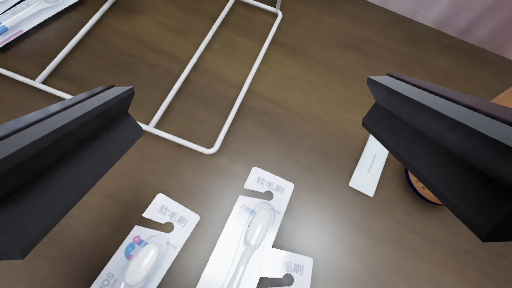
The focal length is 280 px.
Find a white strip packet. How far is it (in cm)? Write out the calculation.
Location: (369, 178)
Edge pixels: (359, 160), (381, 170)
Apparent size = sqrt((381 - 359)**2 + (170 - 160)**2) = 24 px
Actual size ~ 2.3 cm
Distance from the camera = focal length * actual size / apparent size = 280 * 2.3 / 24 = 26.8 cm
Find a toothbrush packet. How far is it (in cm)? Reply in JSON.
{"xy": [140, 263], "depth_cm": 19.9}
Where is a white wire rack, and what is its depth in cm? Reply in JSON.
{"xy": [152, 125], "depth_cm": 26.1}
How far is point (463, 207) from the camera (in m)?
0.060
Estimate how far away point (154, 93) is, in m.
0.281
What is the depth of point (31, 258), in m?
0.209
